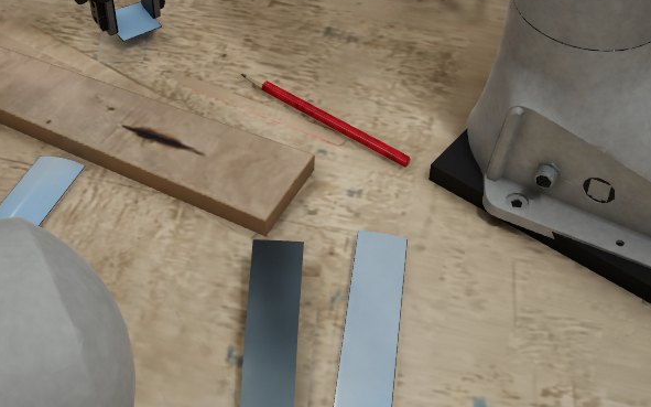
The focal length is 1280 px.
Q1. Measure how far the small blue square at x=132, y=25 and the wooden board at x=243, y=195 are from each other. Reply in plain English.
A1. Approximately 21.1 centimetres.

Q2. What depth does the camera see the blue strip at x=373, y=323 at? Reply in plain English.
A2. 87.1 centimetres.

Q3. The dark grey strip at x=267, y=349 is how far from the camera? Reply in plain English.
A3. Close to 83.6 centimetres.

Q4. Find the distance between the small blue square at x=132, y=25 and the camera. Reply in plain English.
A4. Somewhere near 105.0 centimetres.

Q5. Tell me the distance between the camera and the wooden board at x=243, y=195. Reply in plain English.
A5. 92.8 centimetres from the camera.

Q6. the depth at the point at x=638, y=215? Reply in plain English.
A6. 89.4 centimetres from the camera.

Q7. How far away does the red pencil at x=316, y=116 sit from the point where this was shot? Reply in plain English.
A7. Somewhere near 100.0 centimetres.

